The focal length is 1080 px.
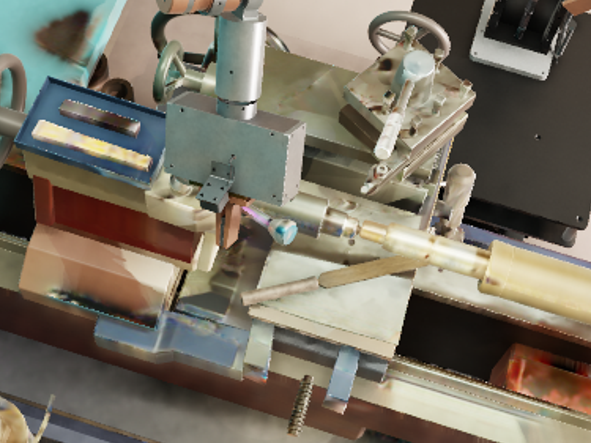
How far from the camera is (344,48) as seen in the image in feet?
9.02

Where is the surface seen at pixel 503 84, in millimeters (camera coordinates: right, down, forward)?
(440, -290, 2276)

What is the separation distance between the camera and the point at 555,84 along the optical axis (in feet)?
7.49

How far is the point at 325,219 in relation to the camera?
1322 millimetres

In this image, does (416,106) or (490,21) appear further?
(490,21)

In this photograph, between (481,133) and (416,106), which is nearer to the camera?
(416,106)

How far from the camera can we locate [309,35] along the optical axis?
276.0 centimetres

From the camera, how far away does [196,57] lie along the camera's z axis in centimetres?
178.6

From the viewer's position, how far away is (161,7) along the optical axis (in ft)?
3.42

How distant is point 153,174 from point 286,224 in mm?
203

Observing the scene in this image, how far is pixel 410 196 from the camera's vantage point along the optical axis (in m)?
1.48

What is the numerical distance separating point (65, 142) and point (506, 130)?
1187 mm

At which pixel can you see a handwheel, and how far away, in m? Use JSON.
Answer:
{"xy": [416, 19], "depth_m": 1.656}

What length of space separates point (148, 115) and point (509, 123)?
1110mm

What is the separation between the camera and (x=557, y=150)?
2216 mm

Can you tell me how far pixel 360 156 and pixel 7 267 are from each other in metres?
0.54

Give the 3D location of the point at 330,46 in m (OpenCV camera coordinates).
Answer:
(0.089, -0.447, 2.750)

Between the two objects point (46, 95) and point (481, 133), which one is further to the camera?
point (481, 133)
